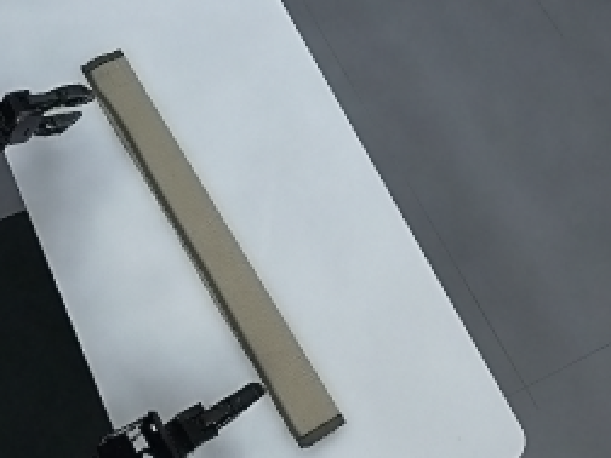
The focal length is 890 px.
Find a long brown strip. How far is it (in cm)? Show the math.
Location: (287, 388)
Opposite edges: (96, 58), (324, 437)
Size in pixels = √((324 − 96)² + (437 − 58)²) = 442 px
True size ≈ 78.9 cm
Depth = focal length × true size ÷ size in pixels = 890 × 78.9 ÷ 442 = 158.9 cm
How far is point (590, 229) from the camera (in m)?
2.517
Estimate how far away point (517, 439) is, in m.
1.473
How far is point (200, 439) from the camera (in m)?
1.253
